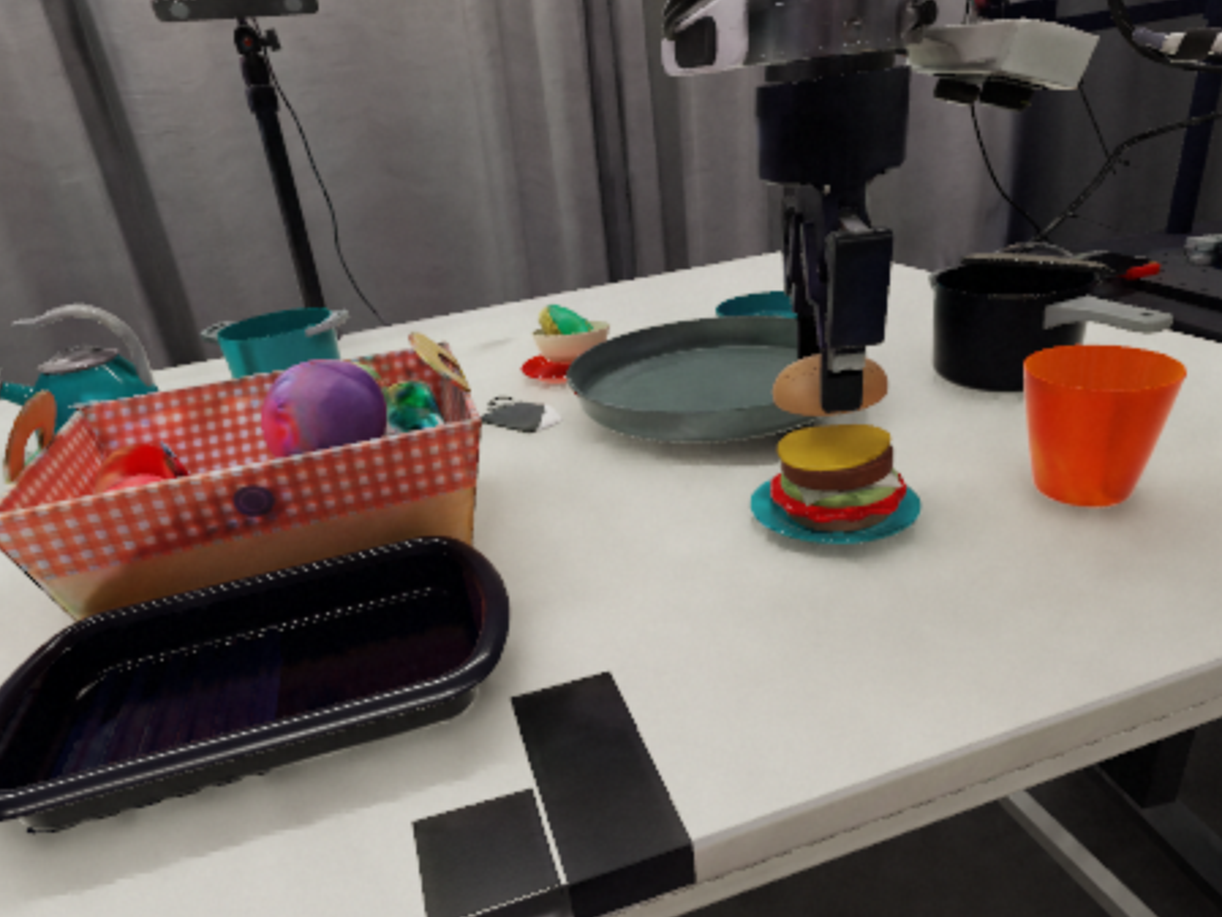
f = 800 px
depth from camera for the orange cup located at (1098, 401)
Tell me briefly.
Roughly 431 mm.
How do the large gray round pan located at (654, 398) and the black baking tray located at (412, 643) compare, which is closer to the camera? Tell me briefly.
The black baking tray, I think.
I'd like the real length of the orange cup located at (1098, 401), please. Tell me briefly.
100 mm.
